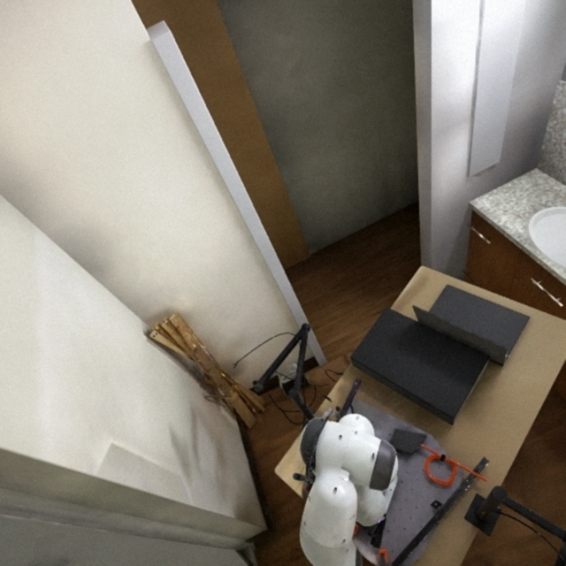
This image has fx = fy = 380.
camera to the point at (237, 432) distance pls
Report lengths in feet.
Answer:
~7.6 feet
How far is the black angular block located at (407, 442) from where the picture was taken (feet)?
Answer:
~4.7 feet
Estimate, in the real 3D scene, the distance from the black angular block located at (407, 442) to the dark grey box located at (470, 325). Report lengths in feet.
Answer:
~1.9 feet
how far between the point at (461, 497) and the point at (31, 350)
Report lengths in feet.
Answer:
~4.7 feet
Tell me whether the point at (461, 497) is closer to the camera than the point at (327, 398).
Answer:
yes
Let me know the depth of the dark grey box located at (470, 325). Report lengths in feet.
Answer:
~5.4 feet
Estimate depth: the point at (305, 532). Report lengths in feet.
Answer:
~2.6 feet
